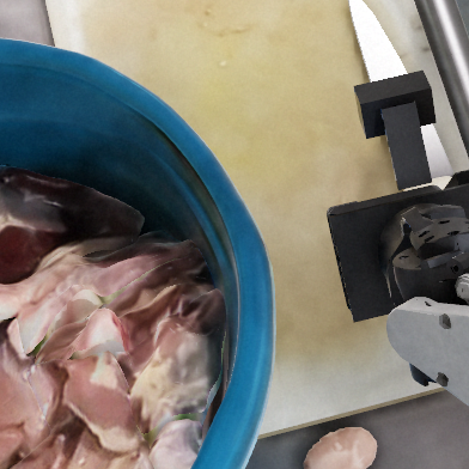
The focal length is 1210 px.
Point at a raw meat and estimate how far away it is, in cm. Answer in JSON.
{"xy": [95, 334], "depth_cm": 75.0}
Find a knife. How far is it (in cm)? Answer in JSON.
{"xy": [379, 46], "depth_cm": 92.8}
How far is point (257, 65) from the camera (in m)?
0.940
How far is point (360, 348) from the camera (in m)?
0.834
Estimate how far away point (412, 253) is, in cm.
60.9
